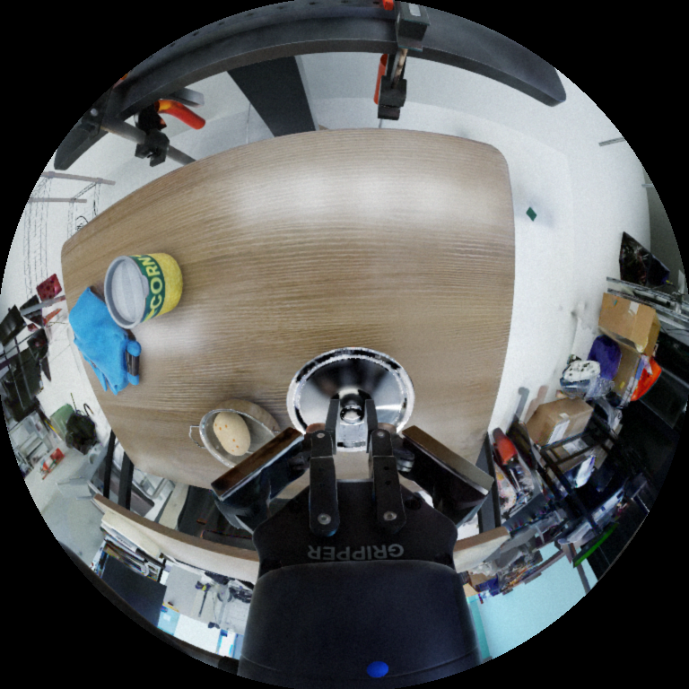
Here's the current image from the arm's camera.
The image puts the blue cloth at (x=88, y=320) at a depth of seventeen centimetres.
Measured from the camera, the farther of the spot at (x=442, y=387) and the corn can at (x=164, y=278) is the spot at (x=442, y=387).
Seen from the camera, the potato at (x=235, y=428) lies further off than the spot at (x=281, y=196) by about five centimetres.
